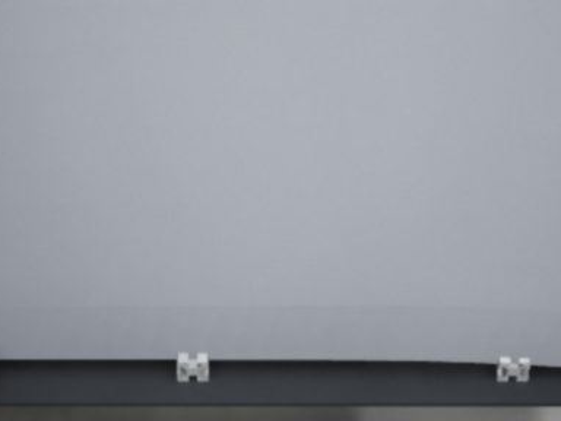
Query: Does the spot at (417, 262) fall at a range of less than 11 feet from the camera? Yes or no?
Result: yes
Query: distance camera the spot at (235, 212)
Result: 7.1 feet
Query: How far off is the spot at (422, 372) from whoever took this picture?
Result: 7.6 feet
Query: The spot at (159, 73) — depth?
Result: 6.7 feet
Query: Based on this photo, what's the distance between the spot at (173, 127) and the spot at (422, 372)?
Result: 1.3 feet
Query: In this picture, how far from the camera is the spot at (173, 127)?
Result: 6.8 feet
